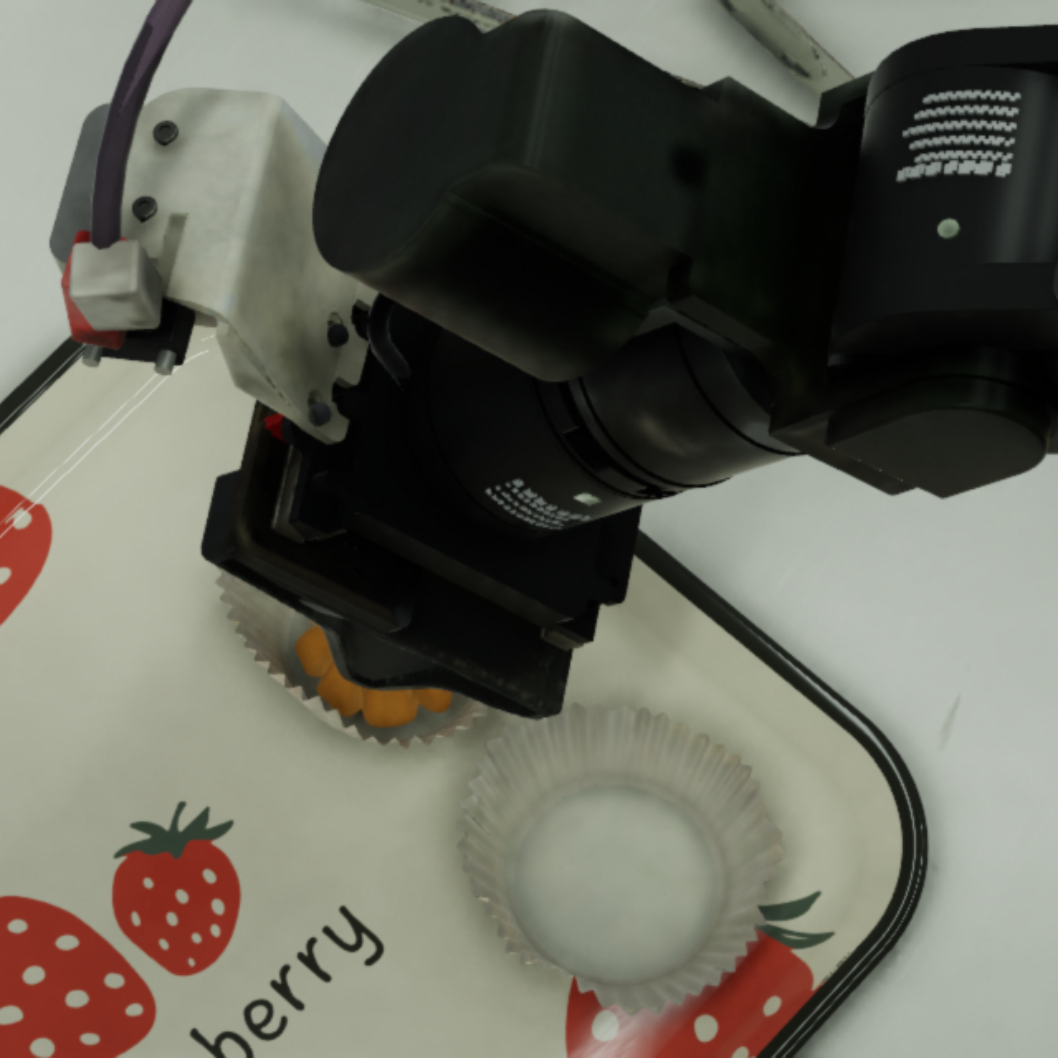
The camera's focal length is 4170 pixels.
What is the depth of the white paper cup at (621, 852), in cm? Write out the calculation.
Physical size ≈ 8.0 cm
Edge pixels: (476, 777), (760, 925)
Apparent size = √((760 - 476)² + (925 - 777)²) = 320 px
Distance from the camera = focal length · physical size / apparent size = 4170 · 8.0 / 320 = 104.2 cm
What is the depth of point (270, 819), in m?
1.074
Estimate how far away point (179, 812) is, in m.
1.075
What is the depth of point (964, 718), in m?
1.090
